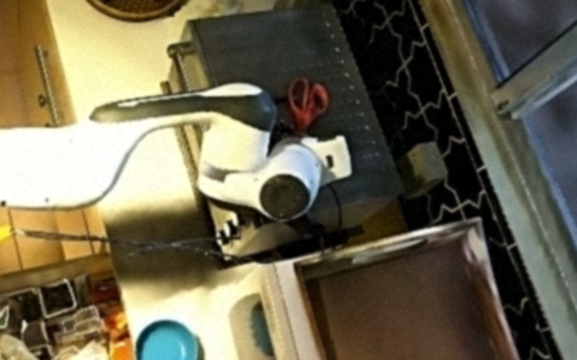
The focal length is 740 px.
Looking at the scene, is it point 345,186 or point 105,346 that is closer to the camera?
point 345,186

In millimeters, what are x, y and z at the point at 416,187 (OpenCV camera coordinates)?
(264, 16, 1523)

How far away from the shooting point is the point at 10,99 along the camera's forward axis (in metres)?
2.45

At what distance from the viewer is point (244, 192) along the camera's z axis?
1.04 meters

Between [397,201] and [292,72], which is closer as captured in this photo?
[292,72]

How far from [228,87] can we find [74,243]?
1053 millimetres

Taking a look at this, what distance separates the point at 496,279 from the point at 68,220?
1.13 metres

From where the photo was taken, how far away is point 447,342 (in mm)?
1244

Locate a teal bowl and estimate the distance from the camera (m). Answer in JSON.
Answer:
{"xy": [172, 347], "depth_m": 1.397}

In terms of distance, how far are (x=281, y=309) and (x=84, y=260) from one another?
0.50 m

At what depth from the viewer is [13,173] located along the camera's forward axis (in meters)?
0.91

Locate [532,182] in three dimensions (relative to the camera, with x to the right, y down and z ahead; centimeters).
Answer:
(46.4, 0.4, 139.7)

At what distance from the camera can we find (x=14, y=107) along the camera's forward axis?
2.44m

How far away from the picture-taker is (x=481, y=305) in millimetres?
1280

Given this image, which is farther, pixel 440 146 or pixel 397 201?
pixel 397 201

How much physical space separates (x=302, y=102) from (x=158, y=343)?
53.0 centimetres

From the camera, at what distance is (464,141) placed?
141.5 centimetres

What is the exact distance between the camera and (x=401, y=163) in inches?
61.22
